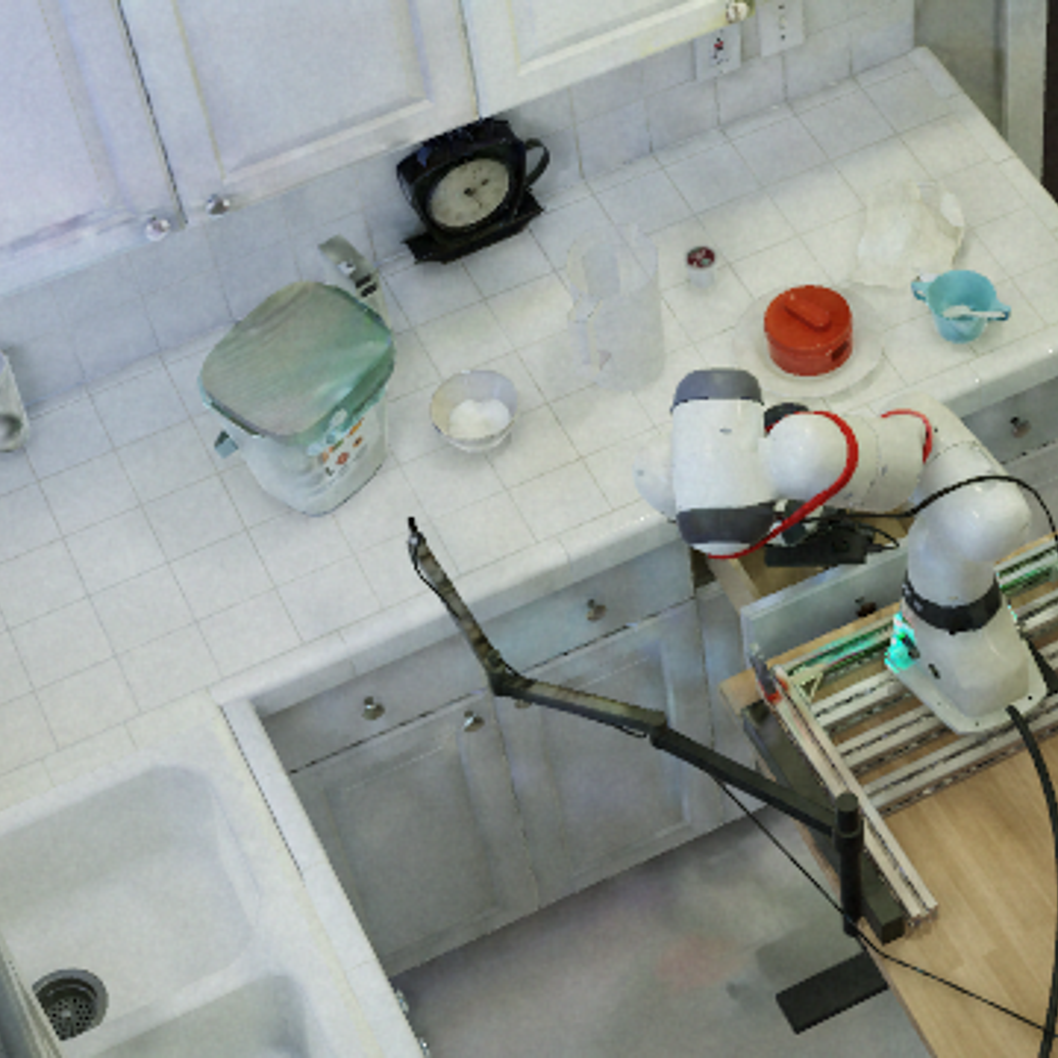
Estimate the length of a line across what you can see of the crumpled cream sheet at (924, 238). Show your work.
Actual span ≈ 14.3 cm
Edges: (864, 223), (957, 247)
Apparent span = √((957 - 864)² + (247 - 223)²) = 96 px
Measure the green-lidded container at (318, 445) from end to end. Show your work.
Actual span ≈ 26.8 cm
Edges: (250, 470), (371, 308)
Apparent span = √((371 - 250)² + (470 - 308)²) = 202 px
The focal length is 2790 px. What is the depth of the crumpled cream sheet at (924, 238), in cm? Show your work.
Depth = focal length · actual span / apparent span = 2790 · 14.3 / 96 = 415.6 cm
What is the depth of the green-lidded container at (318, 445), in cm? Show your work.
Depth = focal length · actual span / apparent span = 2790 · 26.8 / 202 = 370.2 cm
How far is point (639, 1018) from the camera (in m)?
4.312
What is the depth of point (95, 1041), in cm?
333.9
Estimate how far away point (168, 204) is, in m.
3.379
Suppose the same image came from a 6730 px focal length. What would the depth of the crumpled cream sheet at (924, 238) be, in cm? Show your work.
Depth = focal length · actual span / apparent span = 6730 · 14.3 / 96 = 1002.5 cm
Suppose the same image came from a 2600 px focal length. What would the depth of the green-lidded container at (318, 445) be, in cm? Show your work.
Depth = focal length · actual span / apparent span = 2600 · 26.8 / 202 = 345.0 cm
